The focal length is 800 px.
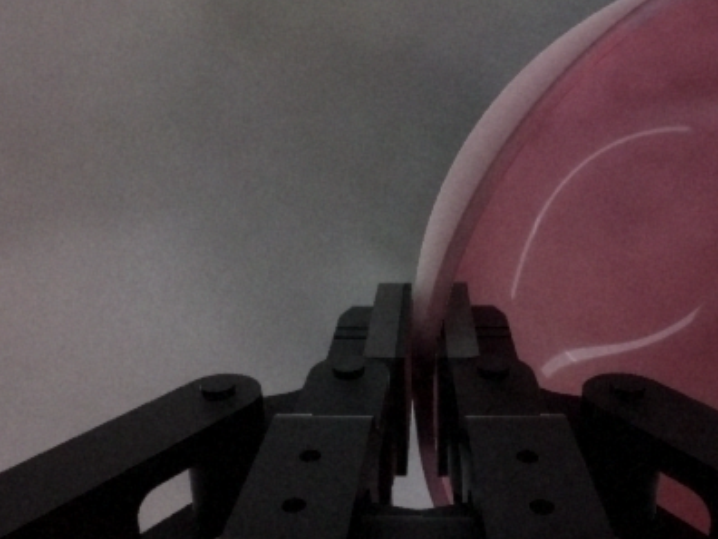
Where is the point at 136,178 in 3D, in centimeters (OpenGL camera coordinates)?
(-6.2, 2.5, -22.8)

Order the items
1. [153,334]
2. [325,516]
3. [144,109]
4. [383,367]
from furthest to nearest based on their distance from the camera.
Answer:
1. [153,334]
2. [144,109]
3. [383,367]
4. [325,516]

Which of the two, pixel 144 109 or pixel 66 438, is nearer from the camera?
pixel 144 109

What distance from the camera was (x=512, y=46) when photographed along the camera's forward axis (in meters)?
0.233

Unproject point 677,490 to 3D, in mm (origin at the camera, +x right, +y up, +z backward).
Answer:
(84, -58, -206)

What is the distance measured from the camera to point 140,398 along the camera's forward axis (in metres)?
0.249

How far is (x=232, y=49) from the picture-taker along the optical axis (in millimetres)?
221

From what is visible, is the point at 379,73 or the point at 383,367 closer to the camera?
the point at 383,367

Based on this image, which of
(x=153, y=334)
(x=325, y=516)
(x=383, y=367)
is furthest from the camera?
(x=153, y=334)

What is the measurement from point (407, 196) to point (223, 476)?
0.471ft

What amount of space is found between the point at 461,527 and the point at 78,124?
17.5 cm

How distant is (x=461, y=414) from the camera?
0.105 m

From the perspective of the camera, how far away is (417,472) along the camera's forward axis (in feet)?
0.899

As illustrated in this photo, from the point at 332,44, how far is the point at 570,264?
8.9cm

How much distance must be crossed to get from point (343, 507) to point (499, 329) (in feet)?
0.230

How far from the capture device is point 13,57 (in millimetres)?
213

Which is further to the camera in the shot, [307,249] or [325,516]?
[307,249]

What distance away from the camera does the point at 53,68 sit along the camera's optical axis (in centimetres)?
21.6

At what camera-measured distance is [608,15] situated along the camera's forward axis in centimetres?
12.6

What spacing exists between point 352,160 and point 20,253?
0.320 feet

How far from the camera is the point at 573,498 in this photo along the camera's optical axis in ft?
0.259

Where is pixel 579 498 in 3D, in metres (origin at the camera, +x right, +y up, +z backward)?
(0.022, -0.023, -0.079)

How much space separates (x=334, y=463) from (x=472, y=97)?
16.9 cm
